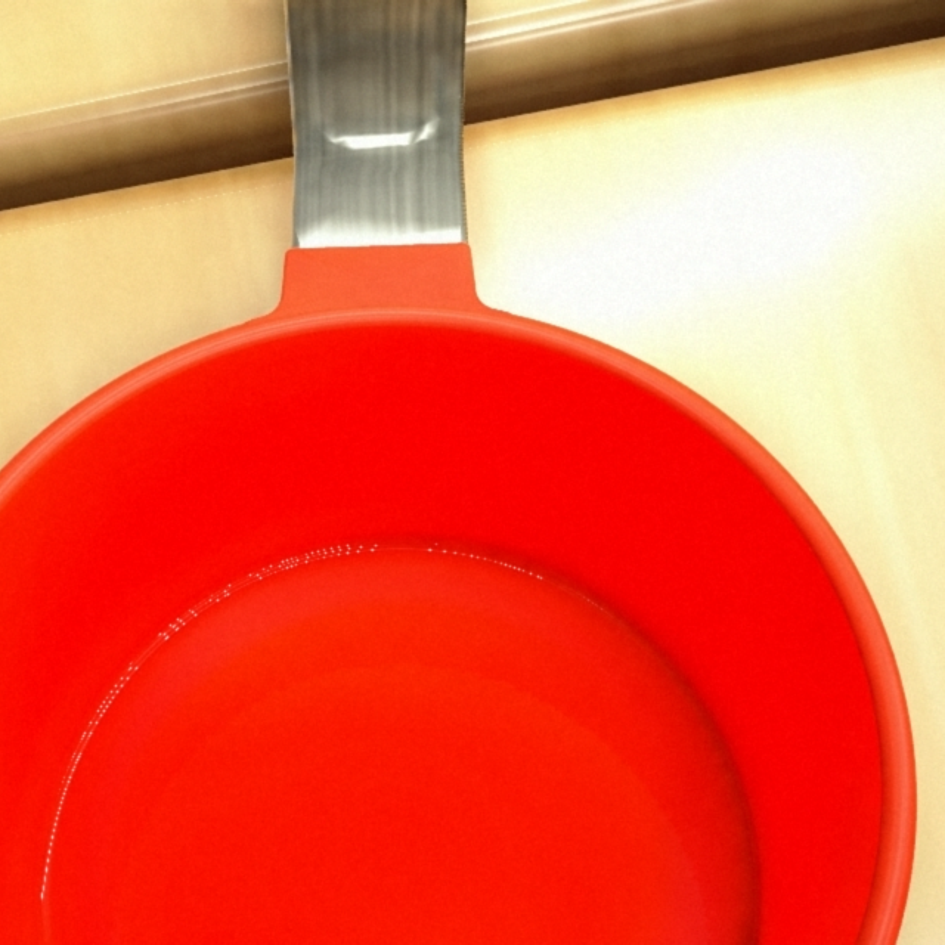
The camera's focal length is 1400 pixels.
sideways move to point (x=901, y=542) (cm; positive means right): +4.8
left/right shift for point (x=733, y=736) (cm; count right as positive): +2.9
gripper approach offset of point (x=733, y=736) (cm): 1.1
tool tip to point (x=901, y=542) along axis (cm): 3.1
point (x=356, y=135) fingertip range (cm): 4.8
